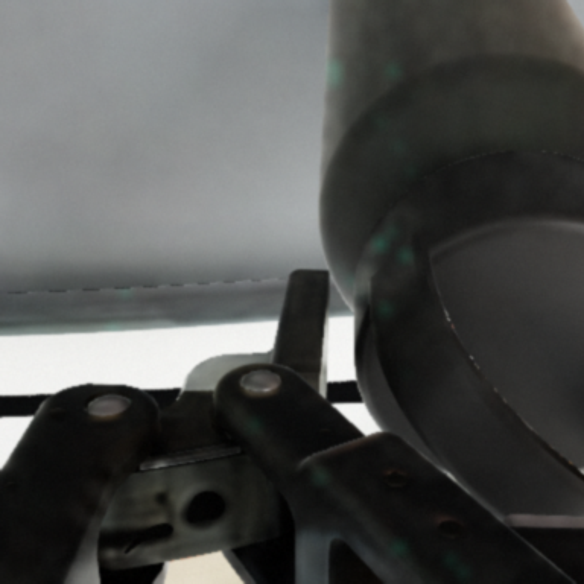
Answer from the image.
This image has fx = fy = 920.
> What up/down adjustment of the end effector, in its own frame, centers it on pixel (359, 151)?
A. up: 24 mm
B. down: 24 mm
A.
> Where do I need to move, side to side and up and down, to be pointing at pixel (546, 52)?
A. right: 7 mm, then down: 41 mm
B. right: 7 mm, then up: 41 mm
B.
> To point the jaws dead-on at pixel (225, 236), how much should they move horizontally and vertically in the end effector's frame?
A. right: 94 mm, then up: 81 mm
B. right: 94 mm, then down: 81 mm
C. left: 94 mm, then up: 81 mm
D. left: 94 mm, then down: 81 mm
D.
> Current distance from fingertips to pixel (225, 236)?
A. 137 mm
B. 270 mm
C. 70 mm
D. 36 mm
B.
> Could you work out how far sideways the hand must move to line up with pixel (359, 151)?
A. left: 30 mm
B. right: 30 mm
A.
